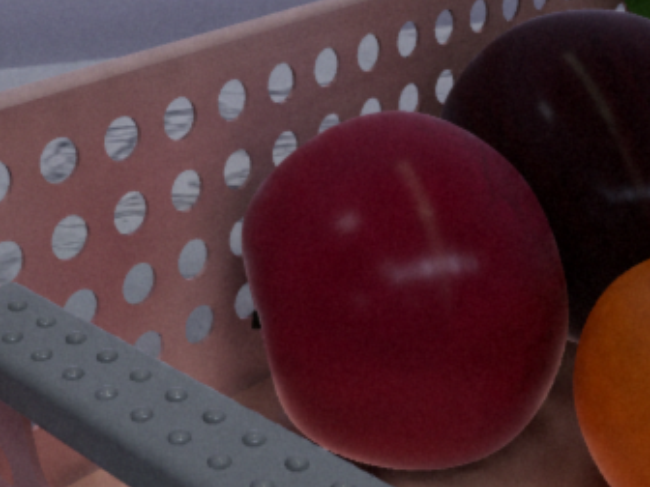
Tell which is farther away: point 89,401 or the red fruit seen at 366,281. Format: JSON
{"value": "red fruit seen at 366,281"}
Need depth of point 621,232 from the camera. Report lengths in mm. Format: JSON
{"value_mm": 244}
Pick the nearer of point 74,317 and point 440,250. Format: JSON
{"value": "point 74,317"}
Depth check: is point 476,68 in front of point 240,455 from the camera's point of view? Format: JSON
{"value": false}
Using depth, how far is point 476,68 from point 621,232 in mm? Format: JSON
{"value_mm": 56}
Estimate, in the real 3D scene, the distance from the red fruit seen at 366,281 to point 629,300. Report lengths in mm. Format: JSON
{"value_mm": 45}
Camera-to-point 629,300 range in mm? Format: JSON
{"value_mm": 198}
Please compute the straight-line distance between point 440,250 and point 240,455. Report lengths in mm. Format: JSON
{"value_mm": 106}
